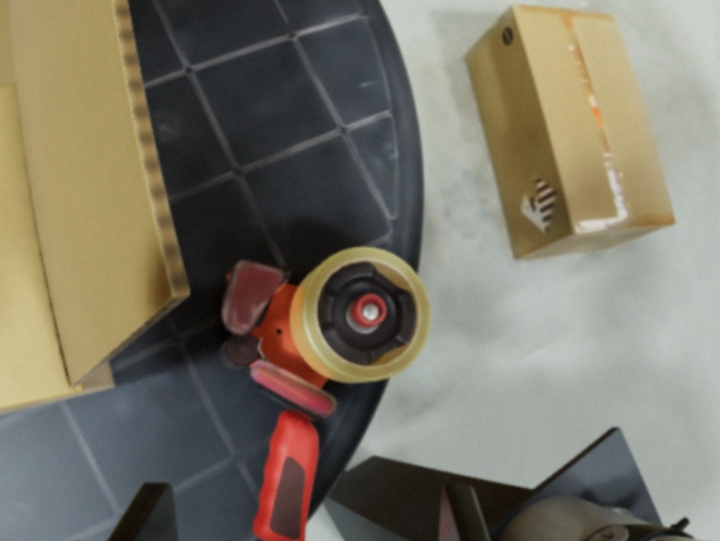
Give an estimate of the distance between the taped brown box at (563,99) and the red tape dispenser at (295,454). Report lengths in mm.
1021 mm.

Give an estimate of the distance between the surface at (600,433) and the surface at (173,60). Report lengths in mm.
1229 mm.

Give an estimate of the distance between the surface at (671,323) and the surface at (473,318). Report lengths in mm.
561 mm.

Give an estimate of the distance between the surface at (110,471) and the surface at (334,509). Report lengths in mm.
683 mm.

